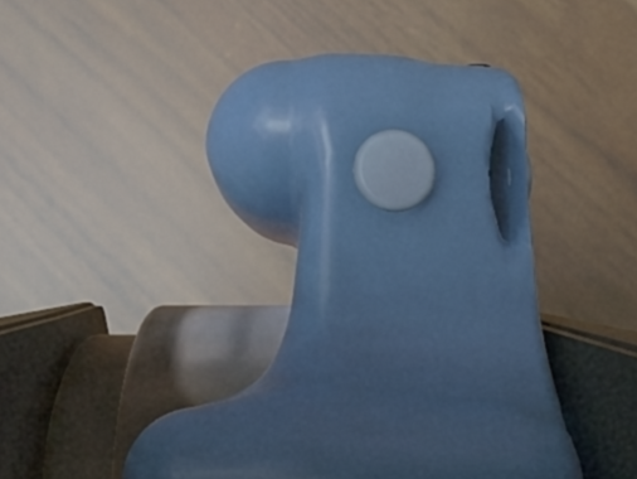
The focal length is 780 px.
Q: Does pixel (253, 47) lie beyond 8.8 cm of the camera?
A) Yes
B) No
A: A)
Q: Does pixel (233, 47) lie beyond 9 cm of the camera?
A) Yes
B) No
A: A)
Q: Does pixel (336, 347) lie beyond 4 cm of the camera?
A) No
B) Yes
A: B)
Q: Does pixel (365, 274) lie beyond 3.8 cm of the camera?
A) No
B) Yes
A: B)
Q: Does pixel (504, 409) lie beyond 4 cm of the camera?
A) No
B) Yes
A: B)
